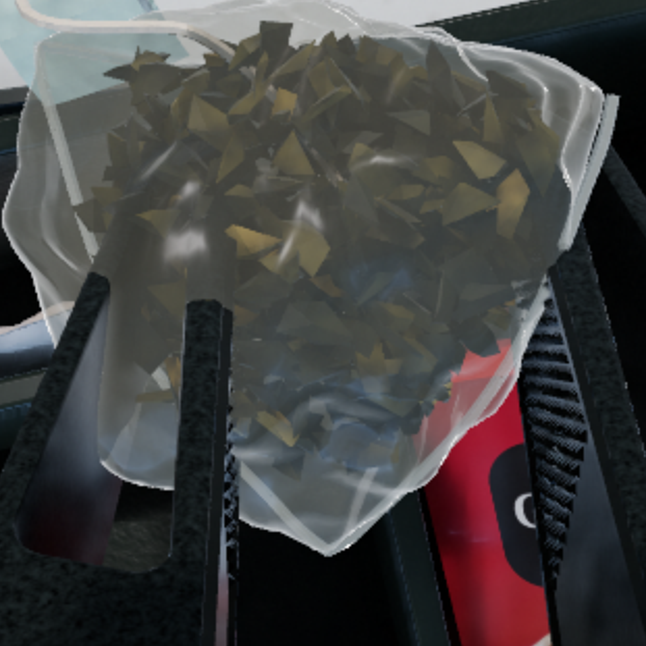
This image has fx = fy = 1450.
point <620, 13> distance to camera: 7.7 in
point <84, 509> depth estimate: 3.9 in
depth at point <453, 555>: 9.0 in
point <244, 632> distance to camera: 10.4 in
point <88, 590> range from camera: 3.1 in
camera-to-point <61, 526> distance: 3.7 in
